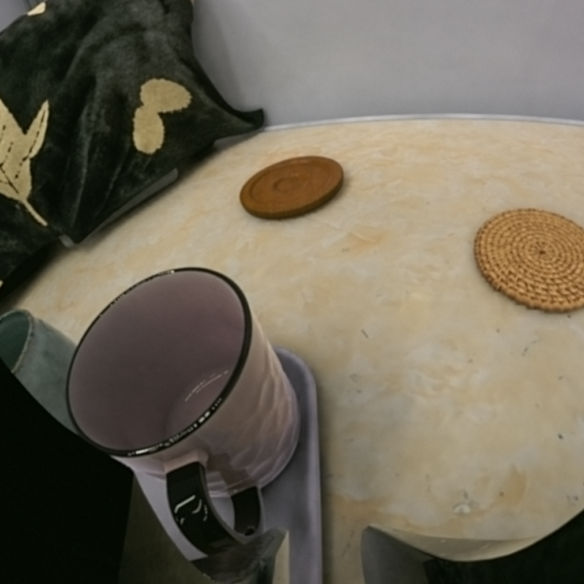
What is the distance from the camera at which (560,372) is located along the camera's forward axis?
0.161m

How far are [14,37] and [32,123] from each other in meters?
0.131

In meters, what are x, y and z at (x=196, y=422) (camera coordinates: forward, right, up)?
(0.105, -0.030, -0.041)

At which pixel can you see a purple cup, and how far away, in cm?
[218, 383], 21.1 cm

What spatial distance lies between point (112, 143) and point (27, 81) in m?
0.136

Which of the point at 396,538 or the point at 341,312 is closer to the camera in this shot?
the point at 396,538

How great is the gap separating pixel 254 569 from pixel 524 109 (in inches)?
21.48

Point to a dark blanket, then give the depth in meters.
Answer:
(6, 177), 0.298 meters

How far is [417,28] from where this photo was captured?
35.0 cm

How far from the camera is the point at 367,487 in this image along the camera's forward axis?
15.7 cm

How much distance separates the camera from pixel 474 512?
0.132 m

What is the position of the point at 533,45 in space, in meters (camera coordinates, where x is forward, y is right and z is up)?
(0.303, 0.306, 0.307)

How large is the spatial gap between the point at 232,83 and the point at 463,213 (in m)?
0.422

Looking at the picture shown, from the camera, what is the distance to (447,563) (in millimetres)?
39

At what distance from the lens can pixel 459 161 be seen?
0.327 metres

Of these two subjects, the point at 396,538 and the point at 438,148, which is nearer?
the point at 396,538

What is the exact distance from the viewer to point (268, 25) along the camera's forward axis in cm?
40.6

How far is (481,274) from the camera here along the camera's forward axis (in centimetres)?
22.5

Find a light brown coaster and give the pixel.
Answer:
(573,271)

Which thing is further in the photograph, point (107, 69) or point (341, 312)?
point (107, 69)
